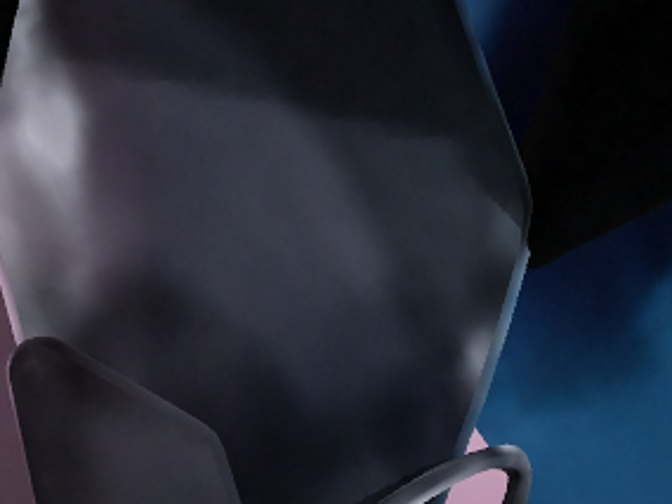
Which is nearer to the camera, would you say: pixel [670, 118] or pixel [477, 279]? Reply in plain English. Going with pixel [670, 118].
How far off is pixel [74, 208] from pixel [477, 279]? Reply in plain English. roughly 3.6 cm
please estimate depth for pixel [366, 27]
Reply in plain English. It's about 11.5 cm away.
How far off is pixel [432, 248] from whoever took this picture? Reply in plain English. Looks like 11.2 cm.
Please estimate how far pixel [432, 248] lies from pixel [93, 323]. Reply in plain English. About 3.1 cm.
